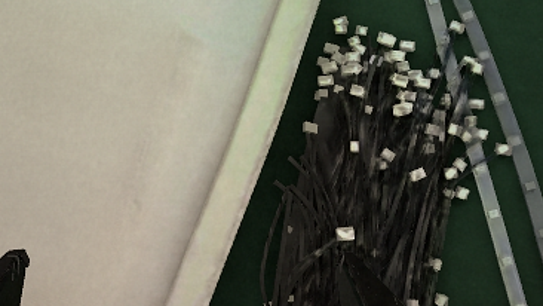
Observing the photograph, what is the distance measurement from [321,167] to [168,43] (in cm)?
11.9

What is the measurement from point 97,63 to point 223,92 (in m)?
0.080

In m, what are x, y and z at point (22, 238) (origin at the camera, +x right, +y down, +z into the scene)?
(-0.144, 0.050, 0.276)

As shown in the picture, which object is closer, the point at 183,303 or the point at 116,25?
the point at 183,303

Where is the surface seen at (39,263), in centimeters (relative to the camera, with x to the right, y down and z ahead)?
(-13.4, 6.4, 27.6)

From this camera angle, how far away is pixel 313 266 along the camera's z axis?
0.298m

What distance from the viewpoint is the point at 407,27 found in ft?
1.079

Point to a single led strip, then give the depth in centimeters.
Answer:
(528,184), 32.1 centimeters

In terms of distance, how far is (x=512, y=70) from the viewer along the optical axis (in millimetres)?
332

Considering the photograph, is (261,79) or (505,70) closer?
(261,79)

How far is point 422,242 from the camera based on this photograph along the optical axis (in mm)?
303

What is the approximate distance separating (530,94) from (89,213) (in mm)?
284

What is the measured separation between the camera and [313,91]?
31.9cm

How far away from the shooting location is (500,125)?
0.328 m

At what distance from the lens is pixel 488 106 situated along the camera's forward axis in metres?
0.329

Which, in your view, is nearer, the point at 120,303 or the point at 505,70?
the point at 120,303

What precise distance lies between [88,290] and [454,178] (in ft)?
0.741

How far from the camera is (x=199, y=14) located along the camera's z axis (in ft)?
0.978
